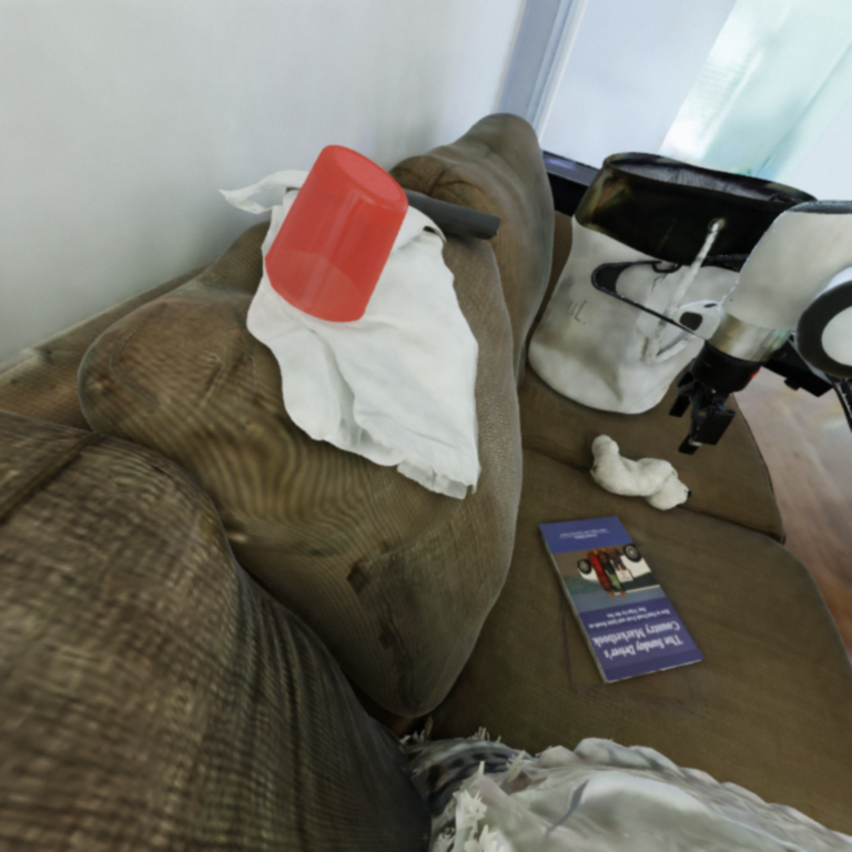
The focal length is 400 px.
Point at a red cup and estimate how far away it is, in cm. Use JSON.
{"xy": [354, 191], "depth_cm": 21.6}
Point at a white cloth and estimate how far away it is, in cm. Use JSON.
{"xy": [422, 398], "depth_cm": 27.9}
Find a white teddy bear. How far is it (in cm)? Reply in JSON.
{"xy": [650, 479], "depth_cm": 72.1}
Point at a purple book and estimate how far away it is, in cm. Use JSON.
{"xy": [597, 589], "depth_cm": 60.0}
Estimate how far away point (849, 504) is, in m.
1.67
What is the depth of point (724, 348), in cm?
52.9
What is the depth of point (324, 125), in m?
0.59
